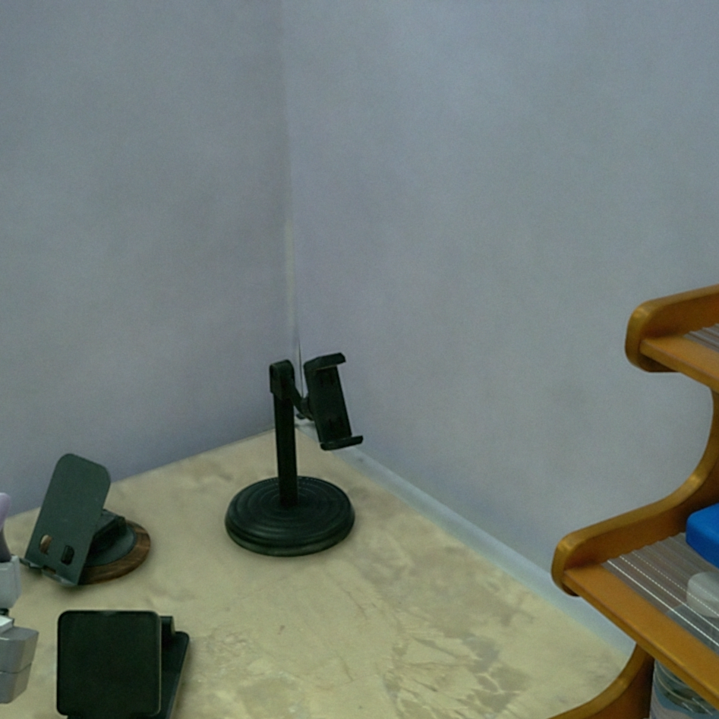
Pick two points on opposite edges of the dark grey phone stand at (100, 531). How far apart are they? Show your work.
Real span ≈ 9.8 cm
Opposite edges: (40, 508), (150, 551)
Apparent span = √((150 − 40)² + (551 − 508)²) = 118 px
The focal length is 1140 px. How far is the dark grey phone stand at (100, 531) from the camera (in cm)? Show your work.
Depth = focal length × real span ÷ apparent span = 1140 × 9.8 ÷ 118 = 94.7 cm
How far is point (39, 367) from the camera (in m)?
1.04
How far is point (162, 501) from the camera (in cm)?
104.4
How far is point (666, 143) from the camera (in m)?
0.73
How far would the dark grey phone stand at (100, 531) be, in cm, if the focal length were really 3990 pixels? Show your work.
Depth = focal length × real span ÷ apparent span = 3990 × 9.8 ÷ 118 = 331.4 cm
